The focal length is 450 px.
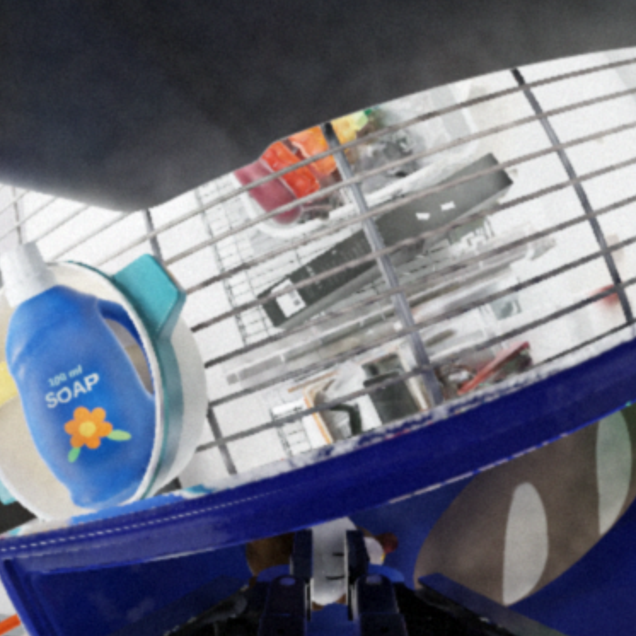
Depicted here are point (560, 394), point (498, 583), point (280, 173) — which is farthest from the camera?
point (280, 173)

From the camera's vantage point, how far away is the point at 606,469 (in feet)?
0.459

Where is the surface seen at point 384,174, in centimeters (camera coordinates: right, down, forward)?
(10.6, -23.1, 68.9)

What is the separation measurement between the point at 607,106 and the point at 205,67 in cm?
115.9

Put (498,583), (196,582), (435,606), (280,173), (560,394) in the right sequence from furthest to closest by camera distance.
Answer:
(280,173) → (196,582) → (498,583) → (435,606) → (560,394)

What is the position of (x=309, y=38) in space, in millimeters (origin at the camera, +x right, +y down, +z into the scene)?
(-3, -98, 135)

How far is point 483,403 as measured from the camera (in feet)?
0.251

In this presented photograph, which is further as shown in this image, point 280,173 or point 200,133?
point 280,173

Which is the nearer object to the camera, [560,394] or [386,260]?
[560,394]

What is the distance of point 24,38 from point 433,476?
0.444 feet

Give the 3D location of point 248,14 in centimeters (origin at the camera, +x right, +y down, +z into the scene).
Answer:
(-2.1, -9.2, 11.3)

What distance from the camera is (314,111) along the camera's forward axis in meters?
0.194

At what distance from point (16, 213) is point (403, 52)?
0.269 metres

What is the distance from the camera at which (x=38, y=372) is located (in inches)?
6.24

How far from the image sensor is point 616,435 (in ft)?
0.471

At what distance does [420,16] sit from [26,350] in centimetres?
20.0

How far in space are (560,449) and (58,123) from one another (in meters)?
0.213

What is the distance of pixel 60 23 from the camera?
0.079 m

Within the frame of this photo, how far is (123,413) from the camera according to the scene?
17.8cm

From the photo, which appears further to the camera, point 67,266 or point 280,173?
point 280,173

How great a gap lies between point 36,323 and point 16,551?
0.097 metres

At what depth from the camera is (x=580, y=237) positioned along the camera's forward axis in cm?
87.8

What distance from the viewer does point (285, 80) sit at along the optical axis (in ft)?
0.523
